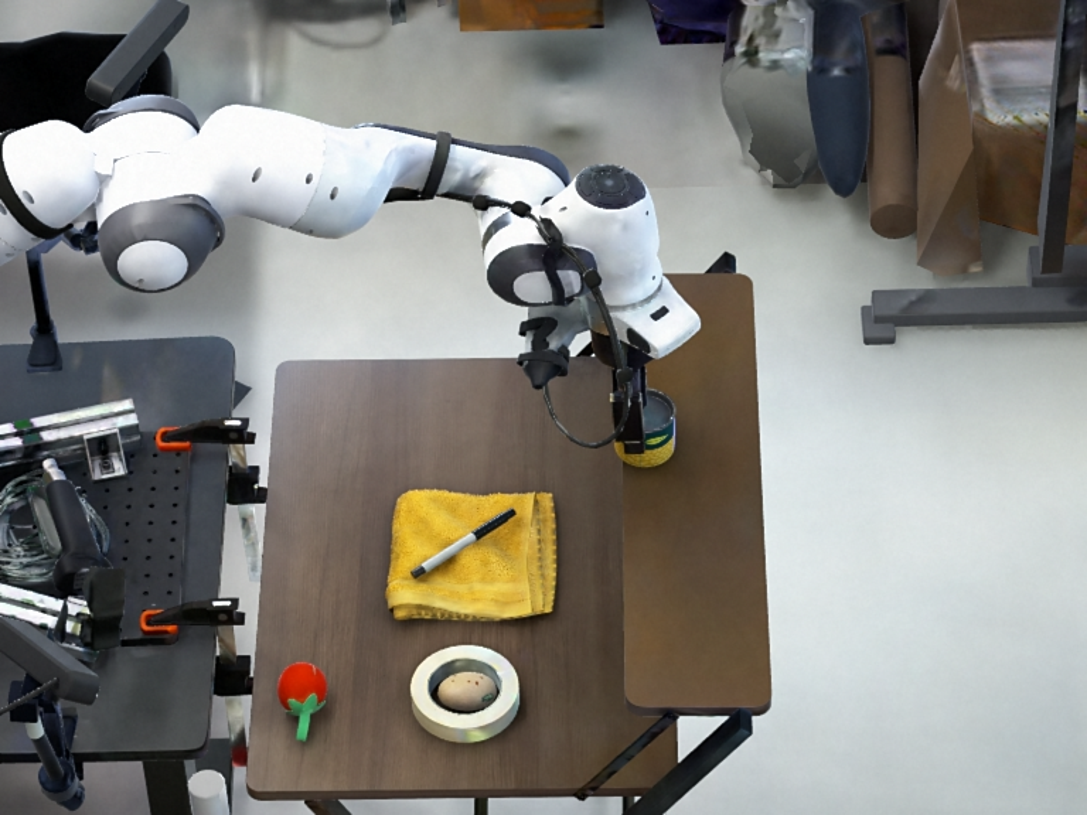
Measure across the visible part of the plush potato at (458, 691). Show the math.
Actual size: about 6.1 cm
Edge pixels: (438, 691), (496, 691)
Size in the image = 496 - 438 = 58 px
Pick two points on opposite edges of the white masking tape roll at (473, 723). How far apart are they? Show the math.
Actual size: about 11.3 cm
Edge pixels: (412, 694), (519, 694)
Size in the image = 519 - 412 = 107 px
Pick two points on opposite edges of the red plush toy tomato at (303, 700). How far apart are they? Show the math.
Actual size: about 4.8 cm
Edge pixels: (277, 687), (318, 708)
Size in the image = sqrt((318 - 277)^2 + (708 - 687)^2) = 46 px
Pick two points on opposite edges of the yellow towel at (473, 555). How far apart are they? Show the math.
Actual size: about 18.0 cm
Edge pixels: (390, 555), (556, 555)
Size in the image = 556 - 390 = 166 px
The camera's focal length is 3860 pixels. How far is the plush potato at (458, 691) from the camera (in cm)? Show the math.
Depth = focal length * actual size / size in the image = 3860 * 6.1 / 58 = 406.0 cm
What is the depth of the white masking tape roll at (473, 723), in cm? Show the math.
Depth = focal length * actual size / size in the image = 3860 * 11.3 / 107 = 407.6 cm
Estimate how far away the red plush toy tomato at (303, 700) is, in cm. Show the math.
Depth = focal length * actual size / size in the image = 3860 * 4.8 / 46 = 402.8 cm
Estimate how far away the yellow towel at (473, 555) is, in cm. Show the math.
Depth = focal length * actual size / size in the image = 3860 * 18.0 / 166 = 418.6 cm
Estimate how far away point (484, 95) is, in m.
5.790
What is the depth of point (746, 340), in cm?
425.7
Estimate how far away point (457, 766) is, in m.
4.014
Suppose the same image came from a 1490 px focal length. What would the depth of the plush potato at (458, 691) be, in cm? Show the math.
Depth = focal length * actual size / size in the image = 1490 * 6.1 / 58 = 156.7 cm
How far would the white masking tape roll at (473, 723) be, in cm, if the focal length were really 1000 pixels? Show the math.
Depth = focal length * actual size / size in the image = 1000 * 11.3 / 107 = 105.6 cm
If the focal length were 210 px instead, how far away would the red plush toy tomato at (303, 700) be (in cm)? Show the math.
Depth = focal length * actual size / size in the image = 210 * 4.8 / 46 = 21.9 cm
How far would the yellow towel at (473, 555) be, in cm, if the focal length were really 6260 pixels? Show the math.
Depth = focal length * actual size / size in the image = 6260 * 18.0 / 166 = 678.8 cm
